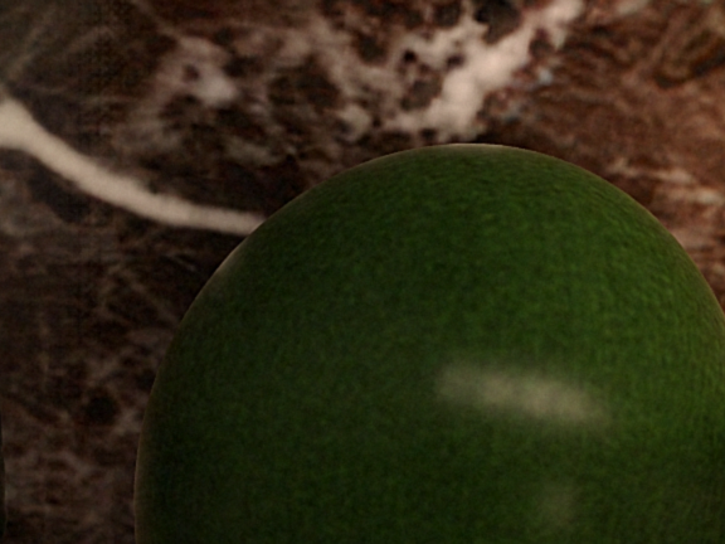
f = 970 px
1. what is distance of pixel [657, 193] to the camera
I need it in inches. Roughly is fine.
From the look of it, pixel [657, 193] is 5 inches from the camera.
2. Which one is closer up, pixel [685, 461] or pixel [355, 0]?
Of pixel [685, 461] and pixel [355, 0], the lower depth value goes to pixel [685, 461].
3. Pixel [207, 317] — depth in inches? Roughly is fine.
Pixel [207, 317] sits 4 inches from the camera.
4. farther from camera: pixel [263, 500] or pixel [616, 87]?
Comparing pixel [263, 500] with pixel [616, 87], the object at greater depth is pixel [616, 87].
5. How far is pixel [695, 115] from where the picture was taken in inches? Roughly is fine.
The distance from the camera to pixel [695, 115] is 5 inches.
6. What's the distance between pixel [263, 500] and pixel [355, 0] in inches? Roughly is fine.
distance from pixel [263, 500] to pixel [355, 0] is roughly 3 inches
